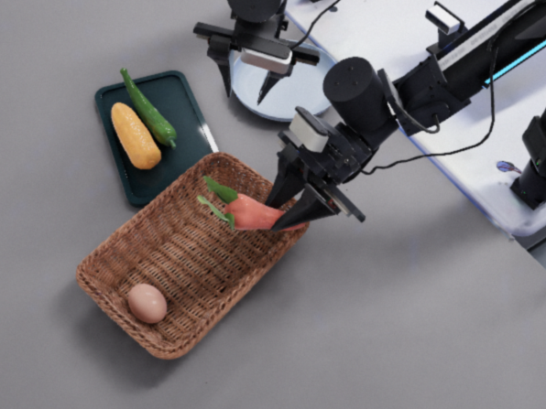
Question: Verify: the pink egg at column 141, row 296 has smaller depth from the camera than the corn at column 143, row 145. Write 1 for yes and 0 for no.
Answer: 1

Question: what depth is the green vegetable at column 142, row 107 at
I need it in millimeters.
Answer: 975 mm

Question: How big is the depth gap between pixel column 166, row 69 and the carrot at column 246, row 213 (millimeters)?
Answer: 391 mm

Question: Compute the depth of pixel column 326, row 390 in camera coordinates. I need it in millimeters.
Answer: 748 mm

Question: Tell me whether pixel column 369, row 192 is closer to the camera than the brown wicker basket at column 120, row 311. Write 1 for yes and 0 for no.
Answer: 0

Question: What's the camera depth reading for pixel column 530, row 142 (millimeters)?
Answer: 819 mm

